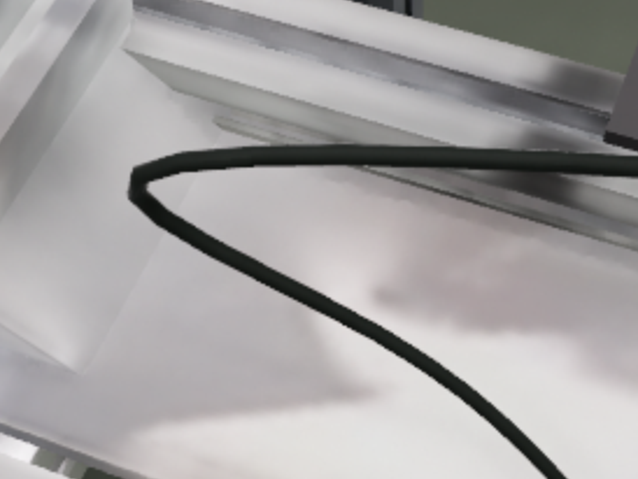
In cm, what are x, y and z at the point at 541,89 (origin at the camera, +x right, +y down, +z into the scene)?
(4.8, -3.2, 27.0)

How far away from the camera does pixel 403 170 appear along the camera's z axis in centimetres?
28.4

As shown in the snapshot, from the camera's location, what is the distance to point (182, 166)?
0.563 ft

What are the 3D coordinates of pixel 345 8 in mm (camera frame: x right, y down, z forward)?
(6, -53, 286)

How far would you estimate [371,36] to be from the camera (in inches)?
11.08

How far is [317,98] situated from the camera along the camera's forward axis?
0.895ft

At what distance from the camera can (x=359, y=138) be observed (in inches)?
10.88

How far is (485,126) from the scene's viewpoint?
0.266 m

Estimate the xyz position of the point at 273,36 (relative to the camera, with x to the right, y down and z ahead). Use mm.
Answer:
(-10, -47, 293)

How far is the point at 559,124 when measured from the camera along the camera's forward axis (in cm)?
27.6

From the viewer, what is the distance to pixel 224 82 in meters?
0.279

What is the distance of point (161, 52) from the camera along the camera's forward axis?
283 millimetres
